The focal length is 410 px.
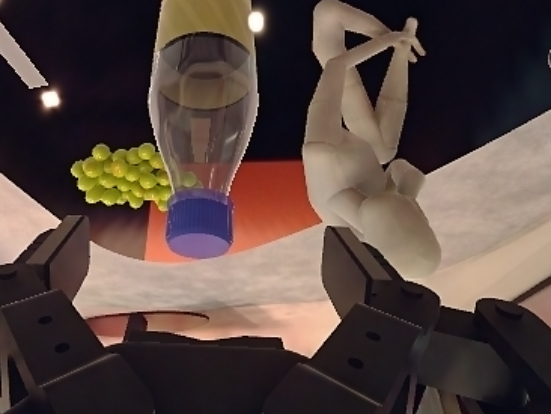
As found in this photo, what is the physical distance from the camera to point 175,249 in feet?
0.612

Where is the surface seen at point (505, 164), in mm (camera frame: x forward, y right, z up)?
(1308, 609, 145)

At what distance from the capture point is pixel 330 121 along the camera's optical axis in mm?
296

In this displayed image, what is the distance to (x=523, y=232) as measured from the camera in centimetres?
172.9

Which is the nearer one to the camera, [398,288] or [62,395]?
[62,395]

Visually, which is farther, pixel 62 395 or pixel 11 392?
pixel 11 392

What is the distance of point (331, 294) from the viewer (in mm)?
148

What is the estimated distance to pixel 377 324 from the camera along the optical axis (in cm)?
9.0

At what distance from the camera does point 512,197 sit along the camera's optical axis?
1482 millimetres

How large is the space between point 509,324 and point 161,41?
0.654 feet

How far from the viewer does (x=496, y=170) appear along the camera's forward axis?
52.47 inches

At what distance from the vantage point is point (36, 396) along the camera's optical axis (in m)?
0.062

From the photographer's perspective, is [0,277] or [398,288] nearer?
[0,277]

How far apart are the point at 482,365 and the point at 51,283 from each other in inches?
4.08

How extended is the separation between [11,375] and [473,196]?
1522mm

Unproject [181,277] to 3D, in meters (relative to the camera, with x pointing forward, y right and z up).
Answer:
(1.992, -0.472, -0.310)

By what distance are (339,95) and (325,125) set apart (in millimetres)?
30
